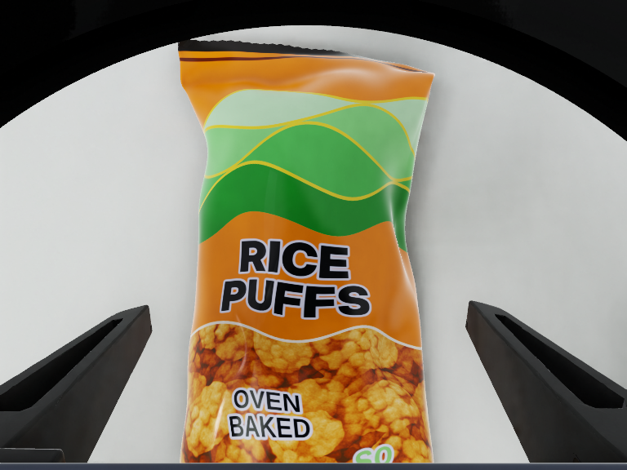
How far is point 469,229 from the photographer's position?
0.642 ft

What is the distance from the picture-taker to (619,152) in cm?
20.2

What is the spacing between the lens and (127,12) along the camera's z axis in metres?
0.015

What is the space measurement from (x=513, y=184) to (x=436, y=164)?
35mm

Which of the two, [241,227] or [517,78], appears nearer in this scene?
[241,227]

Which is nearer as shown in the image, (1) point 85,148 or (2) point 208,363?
(2) point 208,363

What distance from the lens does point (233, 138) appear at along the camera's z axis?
0.165 m

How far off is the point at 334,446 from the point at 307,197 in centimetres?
7.8

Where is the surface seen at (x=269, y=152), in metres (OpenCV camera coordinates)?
(-0.015, -0.028, 0.154)

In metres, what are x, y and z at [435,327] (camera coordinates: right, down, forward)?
(0.050, 0.038, 0.187)

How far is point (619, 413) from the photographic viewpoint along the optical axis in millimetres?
78

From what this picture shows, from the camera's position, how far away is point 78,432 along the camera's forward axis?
91mm

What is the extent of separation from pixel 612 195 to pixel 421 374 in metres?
0.122

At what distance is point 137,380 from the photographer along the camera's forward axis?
0.605ft

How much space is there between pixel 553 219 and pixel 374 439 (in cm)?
12.4

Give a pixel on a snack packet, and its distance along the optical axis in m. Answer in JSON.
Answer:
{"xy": [333, 261], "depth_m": 0.147}

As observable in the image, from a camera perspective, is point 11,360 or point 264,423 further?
point 11,360

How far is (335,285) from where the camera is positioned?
0.146 metres
